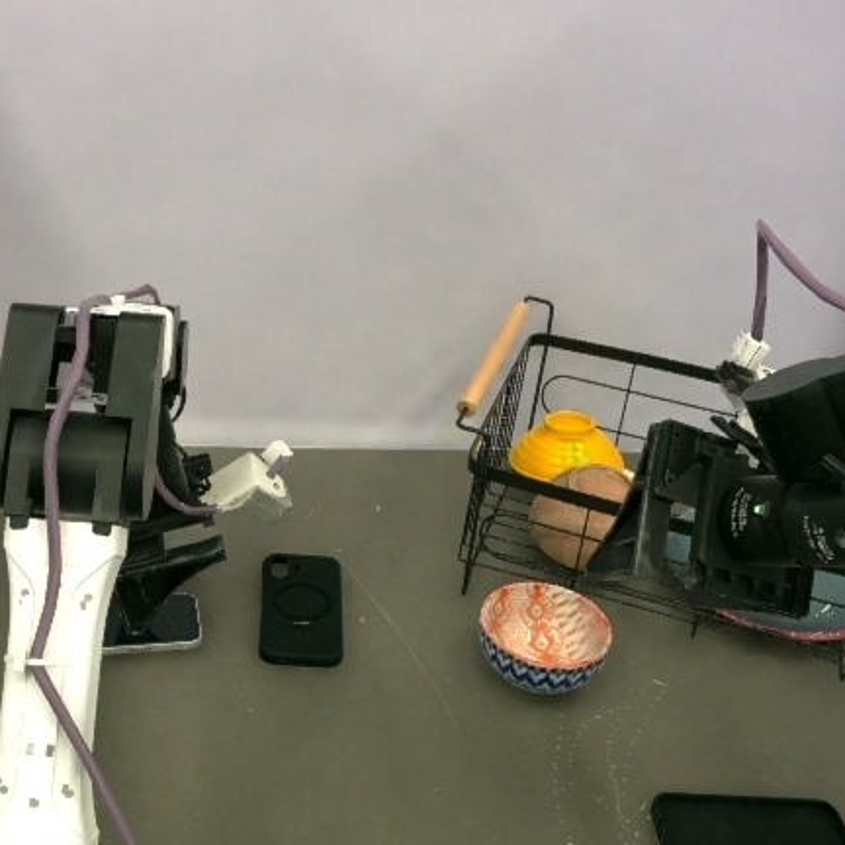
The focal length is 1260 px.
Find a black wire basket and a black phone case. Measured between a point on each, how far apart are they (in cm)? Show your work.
Black wire basket: at (476, 388), depth ≈ 116.5 cm
Black phone case: at (302, 615), depth ≈ 115.5 cm
Gap in the image plane ≈ 26.3 cm
Depth gap = 116.5 - 115.5 = 1.0 cm
Straight-line distance = sqrt(gap in the image plane^2 + depth gap^2) = sqrt(26.3^2 + 1.0^2) = 26.3 cm
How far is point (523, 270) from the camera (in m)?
1.394
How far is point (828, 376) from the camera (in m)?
0.700
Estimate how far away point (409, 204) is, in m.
1.338
